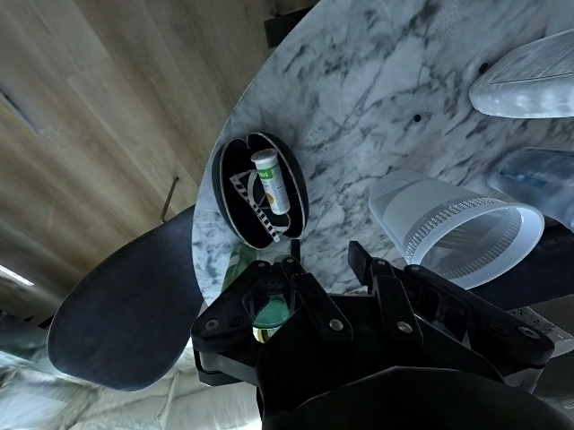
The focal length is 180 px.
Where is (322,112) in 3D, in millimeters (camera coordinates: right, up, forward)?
(43, 126, 224)

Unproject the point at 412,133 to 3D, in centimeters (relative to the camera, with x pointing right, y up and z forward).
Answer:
(16.8, 11.0, 24.5)

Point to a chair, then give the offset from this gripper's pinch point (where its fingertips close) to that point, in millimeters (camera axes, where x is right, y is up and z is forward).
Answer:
[134, 342], offset (-487, -350, 375)

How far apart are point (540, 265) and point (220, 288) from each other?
1.876ft

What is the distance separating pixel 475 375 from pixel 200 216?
0.307 m

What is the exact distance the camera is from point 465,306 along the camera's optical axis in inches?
3.37

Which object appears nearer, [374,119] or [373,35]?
[373,35]

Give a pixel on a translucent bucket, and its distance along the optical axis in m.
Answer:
(462, 247), 0.230 m

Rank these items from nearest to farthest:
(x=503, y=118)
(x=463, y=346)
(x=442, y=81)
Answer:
(x=463, y=346) < (x=442, y=81) < (x=503, y=118)

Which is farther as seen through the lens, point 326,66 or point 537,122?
point 537,122

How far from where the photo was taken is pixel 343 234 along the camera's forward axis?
12.98 inches

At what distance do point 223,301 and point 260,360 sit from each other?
0.102 feet

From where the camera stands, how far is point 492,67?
207 mm

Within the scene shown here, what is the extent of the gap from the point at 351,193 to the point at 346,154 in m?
0.064

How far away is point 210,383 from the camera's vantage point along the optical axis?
7.3 centimetres

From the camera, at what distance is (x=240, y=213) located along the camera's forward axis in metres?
0.267

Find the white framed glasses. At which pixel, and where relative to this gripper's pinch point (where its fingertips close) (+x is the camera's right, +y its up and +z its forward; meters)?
(252,176), offset (-0.078, 0.082, 0.067)

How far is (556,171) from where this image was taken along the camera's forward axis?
21.2 centimetres

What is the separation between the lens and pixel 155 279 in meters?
0.646

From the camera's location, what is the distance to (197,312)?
29.85 inches
